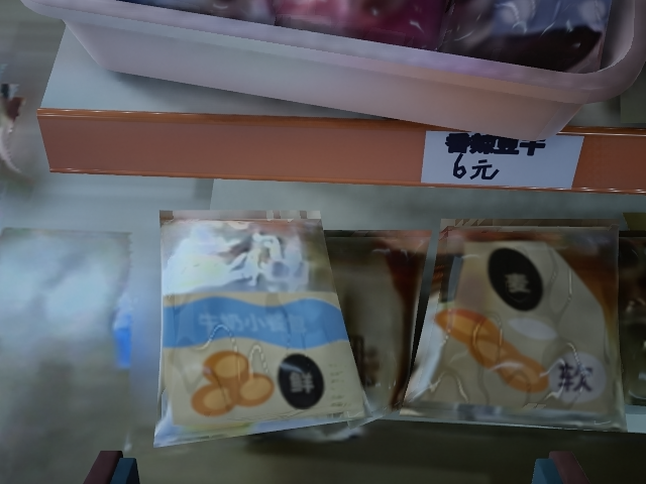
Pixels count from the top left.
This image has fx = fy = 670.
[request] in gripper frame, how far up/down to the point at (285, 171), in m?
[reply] Down: 0.037 m
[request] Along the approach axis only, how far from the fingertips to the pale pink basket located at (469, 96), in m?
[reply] 0.246 m
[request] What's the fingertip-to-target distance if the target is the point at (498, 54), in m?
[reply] 0.265 m
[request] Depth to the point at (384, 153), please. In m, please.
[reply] 0.420 m
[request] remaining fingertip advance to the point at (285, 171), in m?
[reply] 0.296 m
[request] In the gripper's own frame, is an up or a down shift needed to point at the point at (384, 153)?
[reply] Down
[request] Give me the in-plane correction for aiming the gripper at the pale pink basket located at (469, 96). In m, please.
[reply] Right: 0.077 m, then up: 0.023 m
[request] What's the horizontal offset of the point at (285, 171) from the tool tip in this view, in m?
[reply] Left: 0.027 m
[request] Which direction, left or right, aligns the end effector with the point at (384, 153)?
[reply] Right
